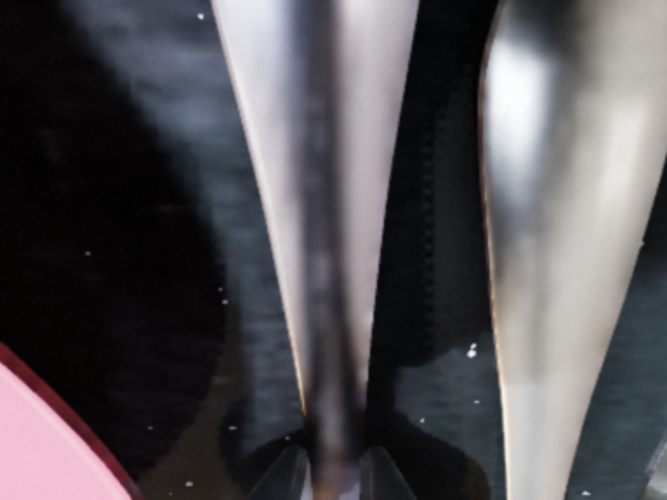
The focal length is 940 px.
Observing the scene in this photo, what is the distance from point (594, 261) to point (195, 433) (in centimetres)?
6.7

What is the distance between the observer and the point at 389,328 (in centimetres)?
11.6

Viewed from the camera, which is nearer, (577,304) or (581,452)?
(577,304)

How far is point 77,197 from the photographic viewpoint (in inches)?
3.96

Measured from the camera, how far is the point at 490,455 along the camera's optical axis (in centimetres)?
13.8

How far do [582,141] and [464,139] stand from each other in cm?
1.3

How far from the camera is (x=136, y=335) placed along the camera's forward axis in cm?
11.8

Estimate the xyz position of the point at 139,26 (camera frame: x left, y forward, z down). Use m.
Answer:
(0.017, 0.084, -0.020)

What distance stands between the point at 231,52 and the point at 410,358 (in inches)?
2.53

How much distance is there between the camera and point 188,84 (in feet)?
0.292

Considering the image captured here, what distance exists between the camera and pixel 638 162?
0.086 m

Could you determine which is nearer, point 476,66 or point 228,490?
point 476,66

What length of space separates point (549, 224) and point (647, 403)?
0.047m

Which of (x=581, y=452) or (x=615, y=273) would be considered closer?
(x=615, y=273)

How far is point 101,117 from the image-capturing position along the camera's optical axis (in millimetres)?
92

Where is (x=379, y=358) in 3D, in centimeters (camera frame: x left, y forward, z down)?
(-0.6, 12.1, 1.4)

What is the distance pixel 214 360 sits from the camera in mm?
122
